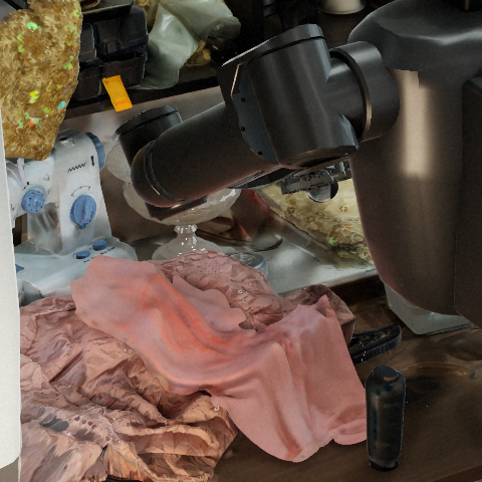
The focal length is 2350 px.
how wide would u say the dark cylinder at column 378, row 406 is
In m, please. Format: JSON

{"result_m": 0.04}

Please report the distance between the lens and the black toolbox at column 135, row 28. In m, please. Format: JSON

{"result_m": 3.04}

What is the direct line distance between the black toolbox at column 135, row 28 and the dark cylinder at column 378, row 406? In m, please. Format: JSON

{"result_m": 0.60}

